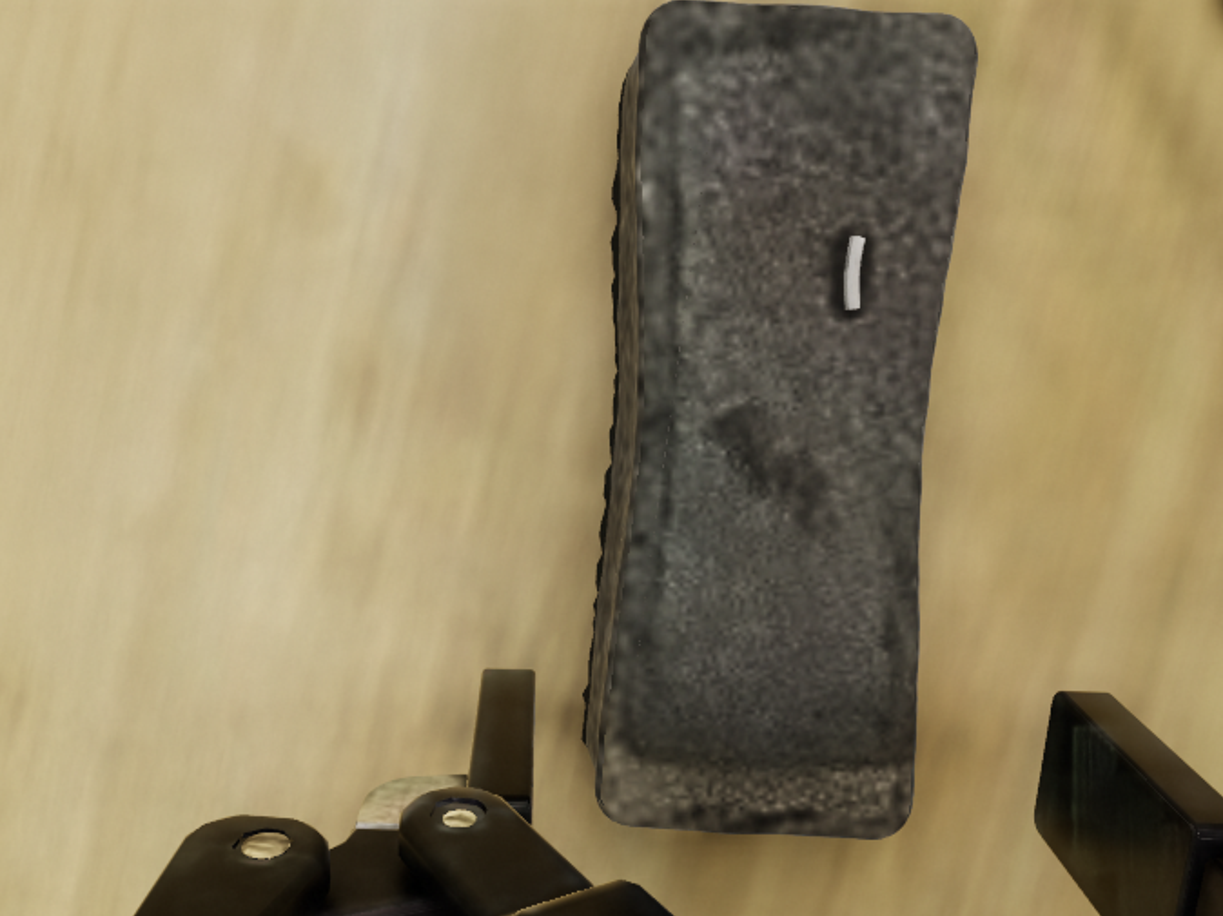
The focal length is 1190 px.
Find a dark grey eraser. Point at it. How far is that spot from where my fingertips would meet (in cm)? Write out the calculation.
Where the fingertips would meet: pixel (775, 719), depth ≈ 17.1 cm
Dark grey eraser: pixel (726, 318), depth ≈ 17.4 cm
Forward = object depth − fingertip depth = 17.4 − 17.1 = 0.3 cm
Right of the fingertips ≈ -0.7 cm
Down from the fingertips ≈ -5.8 cm
Straight-line distance = √(forward² + right² + down²) = √(0.3² + (-0.7)² + (-5.8)²) = 5.8 cm
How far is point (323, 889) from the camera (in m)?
0.111
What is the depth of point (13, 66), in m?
0.201
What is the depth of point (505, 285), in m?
0.204
